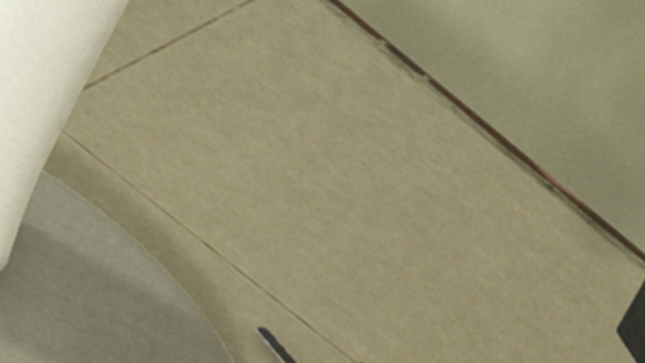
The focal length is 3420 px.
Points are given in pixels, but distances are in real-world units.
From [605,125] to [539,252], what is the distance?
1521 mm

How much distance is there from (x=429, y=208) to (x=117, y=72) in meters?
0.149

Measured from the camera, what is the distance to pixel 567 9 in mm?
2938

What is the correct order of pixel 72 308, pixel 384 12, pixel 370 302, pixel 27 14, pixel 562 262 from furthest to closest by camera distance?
1. pixel 384 12
2. pixel 562 262
3. pixel 370 302
4. pixel 72 308
5. pixel 27 14

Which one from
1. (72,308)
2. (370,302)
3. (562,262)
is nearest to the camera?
(72,308)

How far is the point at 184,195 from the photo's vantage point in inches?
50.87

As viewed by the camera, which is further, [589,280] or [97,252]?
[589,280]

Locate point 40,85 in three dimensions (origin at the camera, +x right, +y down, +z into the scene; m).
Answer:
(-0.083, -0.028, 1.004)

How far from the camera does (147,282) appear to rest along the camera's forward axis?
109.8 cm

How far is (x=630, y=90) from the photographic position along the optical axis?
9.607ft

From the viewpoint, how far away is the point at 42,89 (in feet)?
3.298

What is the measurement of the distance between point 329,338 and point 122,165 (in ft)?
0.337

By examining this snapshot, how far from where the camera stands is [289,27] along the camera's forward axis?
1476 millimetres

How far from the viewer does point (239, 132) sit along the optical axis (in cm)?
136.4

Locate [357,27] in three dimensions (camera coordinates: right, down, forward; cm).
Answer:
(1.6, -6.8, 151.8)

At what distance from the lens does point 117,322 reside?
41.98 inches

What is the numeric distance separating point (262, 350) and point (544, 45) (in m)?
1.747

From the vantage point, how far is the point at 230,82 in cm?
139.7

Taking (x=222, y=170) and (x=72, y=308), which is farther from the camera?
(x=222, y=170)

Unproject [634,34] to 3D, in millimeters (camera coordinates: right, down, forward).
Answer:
(266, -126, 2917)

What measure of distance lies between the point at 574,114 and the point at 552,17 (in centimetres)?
8.6

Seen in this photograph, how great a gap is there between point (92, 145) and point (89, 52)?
27.3cm

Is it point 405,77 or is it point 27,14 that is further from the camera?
point 405,77
